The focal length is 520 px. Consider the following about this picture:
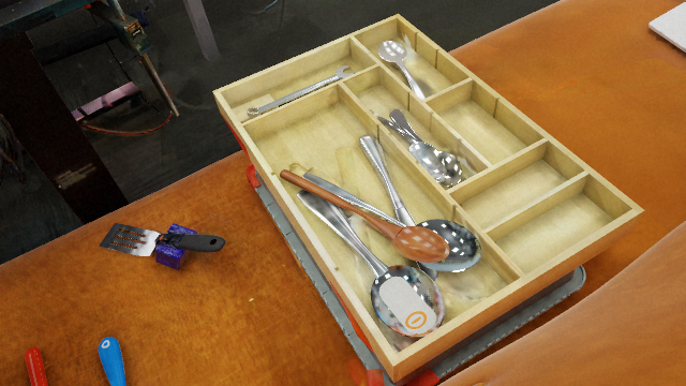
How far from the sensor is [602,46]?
926 millimetres

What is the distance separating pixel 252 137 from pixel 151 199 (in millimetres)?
254

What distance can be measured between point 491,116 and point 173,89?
4.488 feet

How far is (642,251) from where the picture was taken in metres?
0.679

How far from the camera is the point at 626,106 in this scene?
825 mm

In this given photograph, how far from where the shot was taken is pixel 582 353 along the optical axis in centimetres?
31.9

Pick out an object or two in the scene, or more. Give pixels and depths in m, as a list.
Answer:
- brown spoon (412, 237): 0.546 m
- black handled slotted spatula (179, 238): 0.682 m
- silver spoon (390, 49): 0.773 m

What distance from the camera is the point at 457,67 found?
69.0 centimetres

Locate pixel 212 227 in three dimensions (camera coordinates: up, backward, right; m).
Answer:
(-0.050, -0.748, -0.187)

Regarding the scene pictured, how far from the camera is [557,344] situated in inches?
14.17

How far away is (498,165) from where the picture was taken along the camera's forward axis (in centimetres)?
57.6

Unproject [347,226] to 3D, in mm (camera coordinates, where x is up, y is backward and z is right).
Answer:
(-37, -567, 5)

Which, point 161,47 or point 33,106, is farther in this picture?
point 161,47

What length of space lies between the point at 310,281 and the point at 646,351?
0.448m

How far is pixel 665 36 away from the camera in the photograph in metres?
0.916

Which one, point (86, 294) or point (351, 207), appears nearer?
point (351, 207)

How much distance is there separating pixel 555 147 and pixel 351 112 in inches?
10.28

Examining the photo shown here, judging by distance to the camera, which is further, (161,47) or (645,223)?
(161,47)
